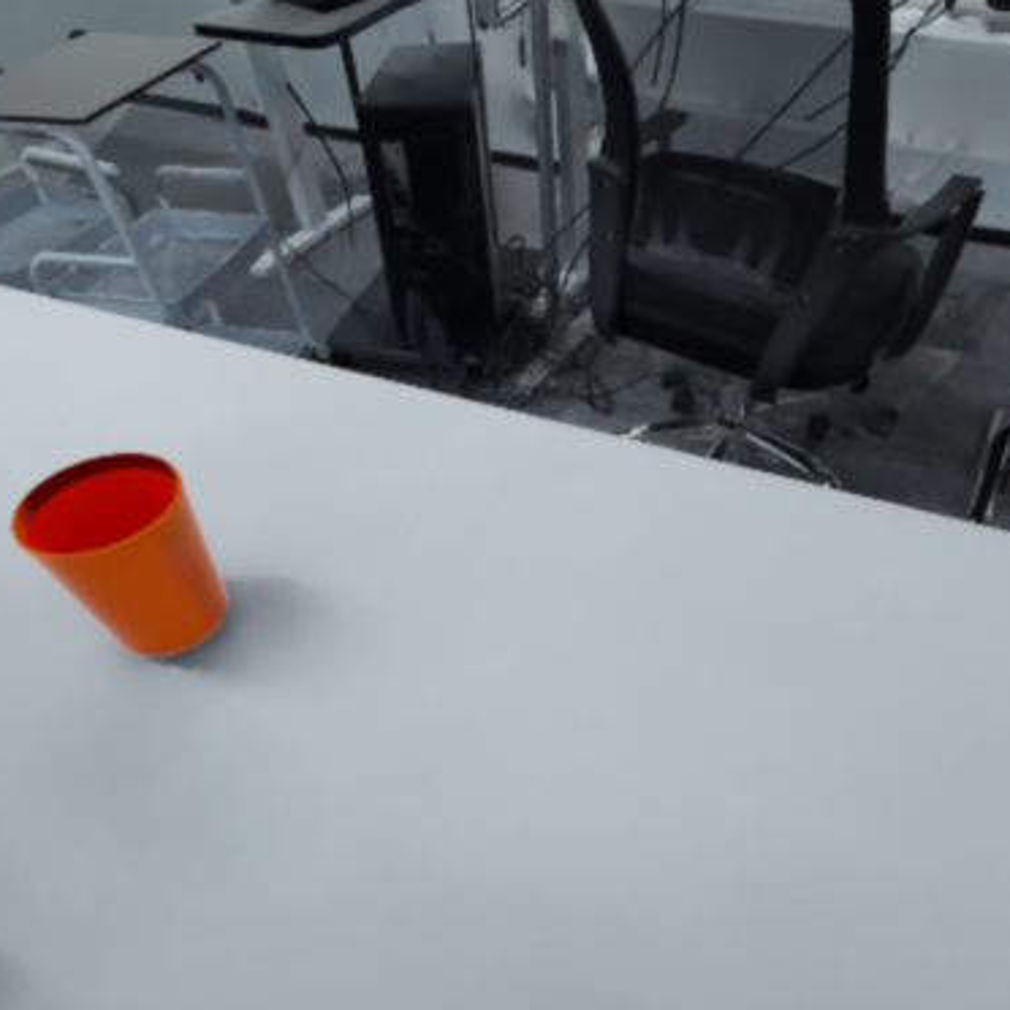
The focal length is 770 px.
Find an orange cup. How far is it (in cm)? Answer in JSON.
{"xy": [101, 536], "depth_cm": 37.8}
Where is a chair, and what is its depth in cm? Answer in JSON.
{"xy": [775, 120], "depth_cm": 95.7}
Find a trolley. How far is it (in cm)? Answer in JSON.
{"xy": [66, 80], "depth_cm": 119.5}
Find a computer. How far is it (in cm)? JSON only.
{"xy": [443, 196], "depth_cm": 151.0}
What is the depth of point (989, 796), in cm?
33.2
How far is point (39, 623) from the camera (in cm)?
39.5
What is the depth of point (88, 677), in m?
0.373
